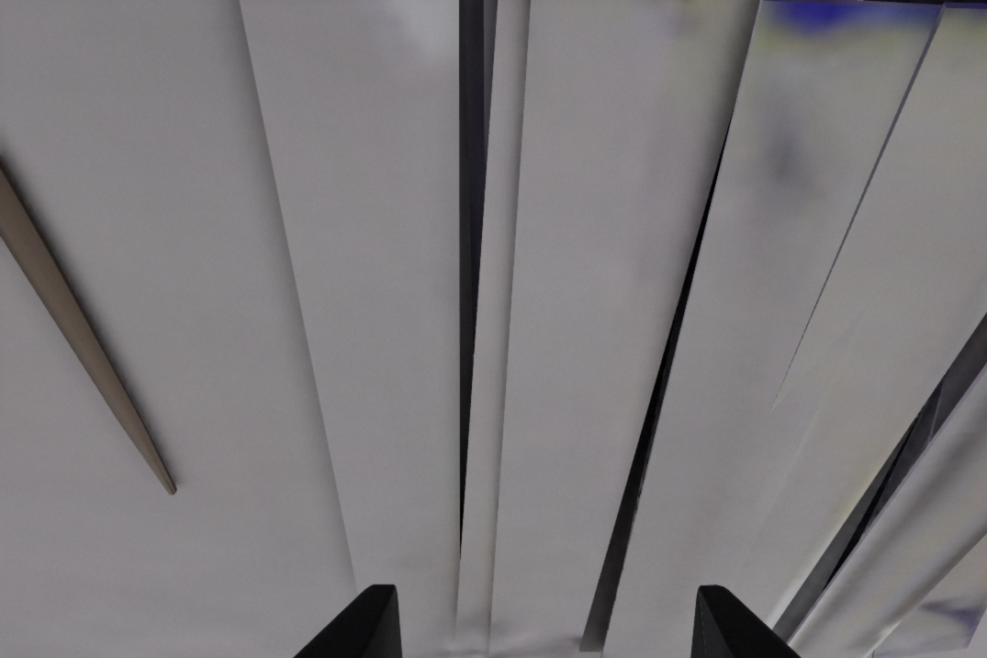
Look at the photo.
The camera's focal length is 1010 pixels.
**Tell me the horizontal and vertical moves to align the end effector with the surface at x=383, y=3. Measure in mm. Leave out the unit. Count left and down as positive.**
+22, -59

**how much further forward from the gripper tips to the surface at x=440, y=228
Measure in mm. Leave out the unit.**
87

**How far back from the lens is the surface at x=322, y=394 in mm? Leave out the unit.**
223

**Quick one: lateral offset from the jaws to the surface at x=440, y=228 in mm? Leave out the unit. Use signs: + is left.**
+19

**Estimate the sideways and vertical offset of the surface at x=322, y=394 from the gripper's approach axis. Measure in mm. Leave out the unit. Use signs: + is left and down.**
+50, +28

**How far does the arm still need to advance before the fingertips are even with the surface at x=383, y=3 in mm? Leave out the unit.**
66

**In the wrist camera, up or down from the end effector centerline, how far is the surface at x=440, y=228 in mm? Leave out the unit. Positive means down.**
-18

